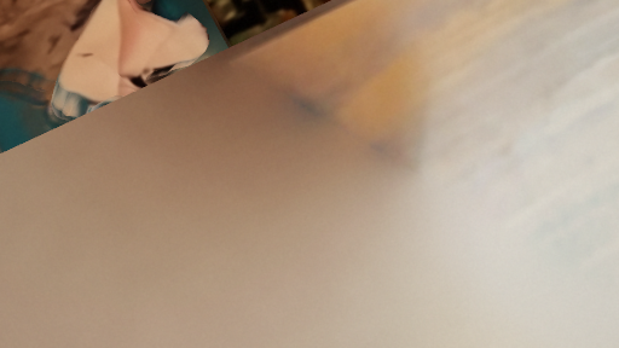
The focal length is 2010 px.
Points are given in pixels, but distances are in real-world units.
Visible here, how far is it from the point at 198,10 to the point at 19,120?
0.106m

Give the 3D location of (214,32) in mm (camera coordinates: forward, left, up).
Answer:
(1000, 47, 71)

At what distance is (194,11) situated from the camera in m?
1.006

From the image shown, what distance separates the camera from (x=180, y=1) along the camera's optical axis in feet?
3.308

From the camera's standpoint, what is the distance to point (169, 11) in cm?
100.6

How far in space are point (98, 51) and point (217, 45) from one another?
0.060 metres

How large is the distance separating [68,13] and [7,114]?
0.059 meters

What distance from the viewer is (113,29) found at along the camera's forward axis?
0.984 m

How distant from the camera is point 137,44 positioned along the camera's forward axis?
3.219 ft

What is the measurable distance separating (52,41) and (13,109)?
38mm

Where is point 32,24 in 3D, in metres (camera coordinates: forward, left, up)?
(0.990, 0.137, 0.074)

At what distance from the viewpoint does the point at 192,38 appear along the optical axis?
98.9cm

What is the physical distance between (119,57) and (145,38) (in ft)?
0.053

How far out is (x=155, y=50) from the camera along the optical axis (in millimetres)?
982

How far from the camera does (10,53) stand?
983mm

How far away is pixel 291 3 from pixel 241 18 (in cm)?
2.7

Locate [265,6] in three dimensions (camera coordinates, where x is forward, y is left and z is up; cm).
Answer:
(99.6, 2.2, 8.3)

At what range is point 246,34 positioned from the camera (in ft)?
3.247
